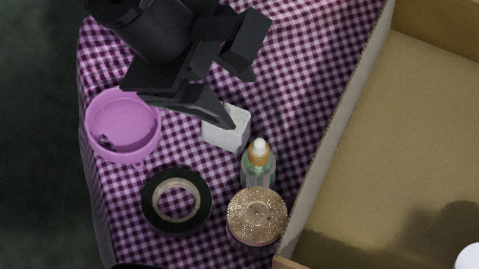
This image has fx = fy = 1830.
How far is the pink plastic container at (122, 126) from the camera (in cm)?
164.5
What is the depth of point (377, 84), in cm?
169.7
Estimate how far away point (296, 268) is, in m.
1.52
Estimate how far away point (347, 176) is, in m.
1.67
